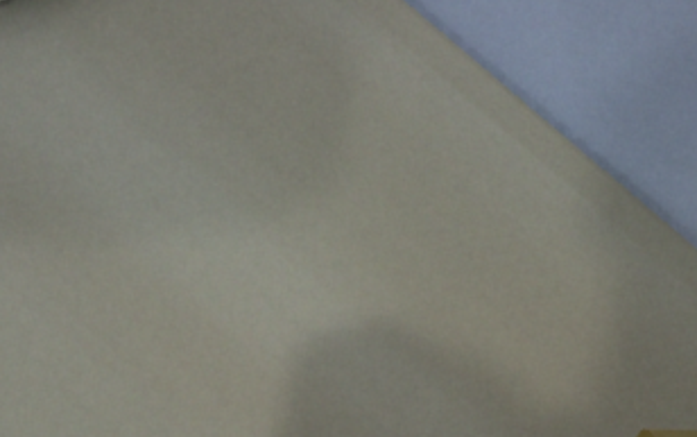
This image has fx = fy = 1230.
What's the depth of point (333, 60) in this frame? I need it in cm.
25.3 centimetres.
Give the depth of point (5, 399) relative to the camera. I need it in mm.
235 millimetres.
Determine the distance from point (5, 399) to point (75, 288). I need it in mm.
25 millimetres.
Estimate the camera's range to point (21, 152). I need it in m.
0.242 metres.
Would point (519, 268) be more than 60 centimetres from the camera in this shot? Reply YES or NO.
NO.
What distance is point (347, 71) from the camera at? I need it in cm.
25.3 centimetres.
